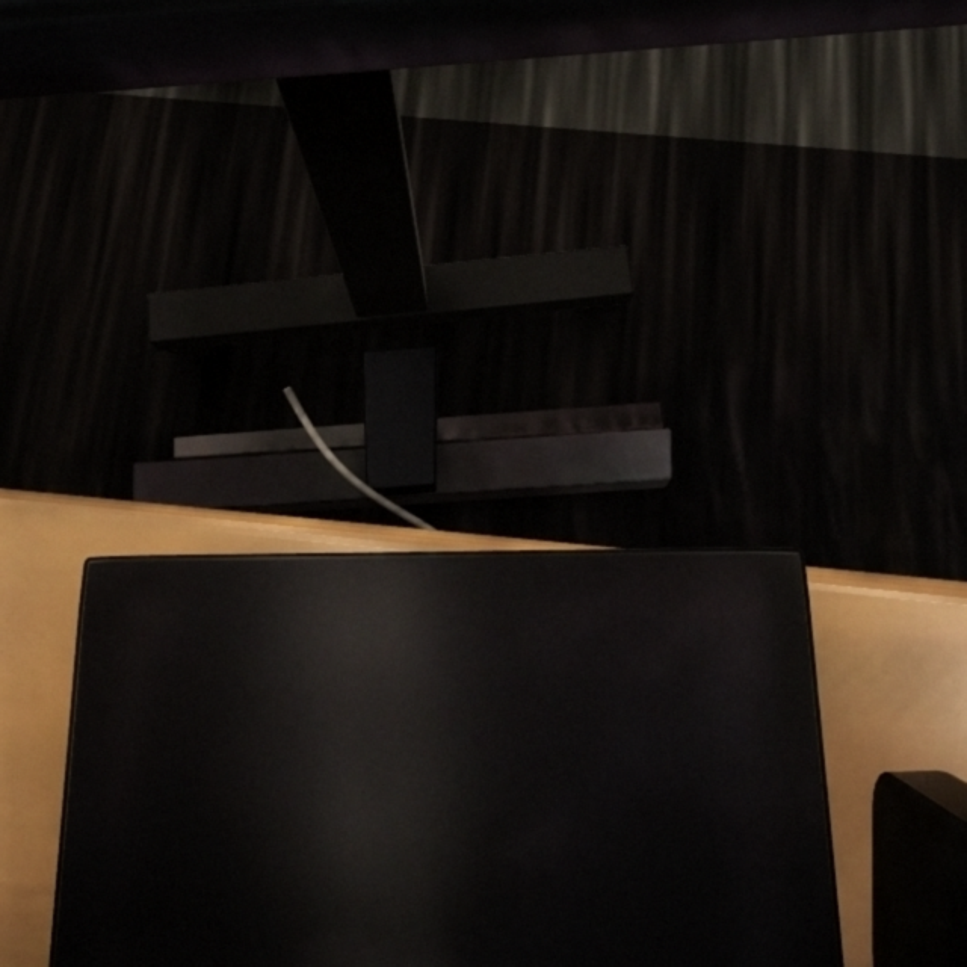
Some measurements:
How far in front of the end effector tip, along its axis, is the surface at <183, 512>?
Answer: I'd say 5.3 centimeters.
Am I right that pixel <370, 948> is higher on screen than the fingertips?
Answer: No.
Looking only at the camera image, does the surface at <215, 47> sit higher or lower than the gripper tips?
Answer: In the camera image, the surface at <215, 47> appears higher than the gripper tips.
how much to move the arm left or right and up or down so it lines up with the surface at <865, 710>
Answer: Move 6.3 centimeters to the right and 0.3 centimeters up.
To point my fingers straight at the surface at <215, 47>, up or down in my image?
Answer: Go up.
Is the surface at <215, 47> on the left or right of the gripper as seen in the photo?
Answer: The surface at <215, 47>? left.
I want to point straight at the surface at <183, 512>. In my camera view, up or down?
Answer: I'd say up.
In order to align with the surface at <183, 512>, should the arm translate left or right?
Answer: Left.
